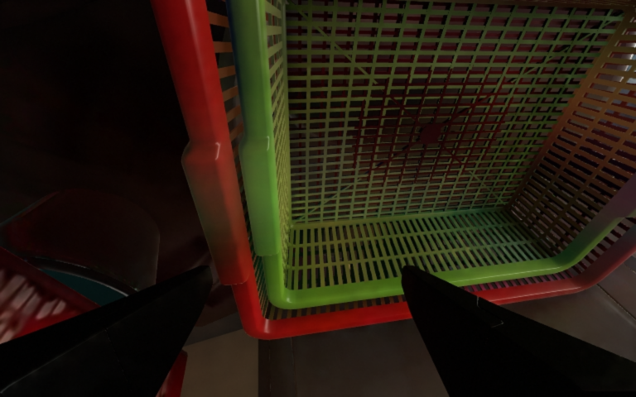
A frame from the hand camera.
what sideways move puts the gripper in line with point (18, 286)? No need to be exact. Left by 12 inches.
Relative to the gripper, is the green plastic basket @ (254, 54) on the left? Yes.
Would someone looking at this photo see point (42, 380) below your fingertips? Yes.
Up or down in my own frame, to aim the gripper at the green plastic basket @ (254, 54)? Up.
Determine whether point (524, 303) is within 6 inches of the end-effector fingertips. No.
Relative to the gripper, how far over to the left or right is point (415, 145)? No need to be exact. Right by 6 inches.
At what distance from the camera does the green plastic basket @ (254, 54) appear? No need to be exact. 4 inches.
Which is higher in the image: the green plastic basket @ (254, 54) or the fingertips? The green plastic basket @ (254, 54).
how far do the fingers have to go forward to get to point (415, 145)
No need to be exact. 13 inches.
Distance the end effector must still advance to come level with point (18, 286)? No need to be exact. 5 inches.
